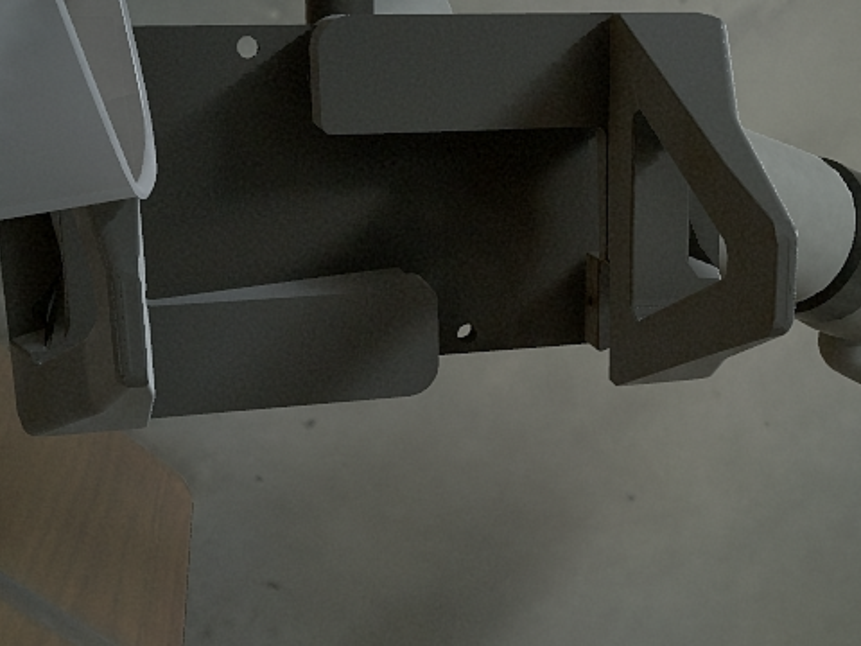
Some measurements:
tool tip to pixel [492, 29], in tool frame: 0.8 cm left, 2.9 cm up, 14.8 cm forward
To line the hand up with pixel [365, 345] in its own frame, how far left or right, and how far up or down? 3.1 cm left, 2.5 cm down
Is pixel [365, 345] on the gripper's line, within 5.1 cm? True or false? True
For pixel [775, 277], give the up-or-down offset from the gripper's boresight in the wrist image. 0.2 cm up
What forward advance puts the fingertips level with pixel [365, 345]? 13.9 cm
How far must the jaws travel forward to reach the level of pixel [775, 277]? 8.0 cm
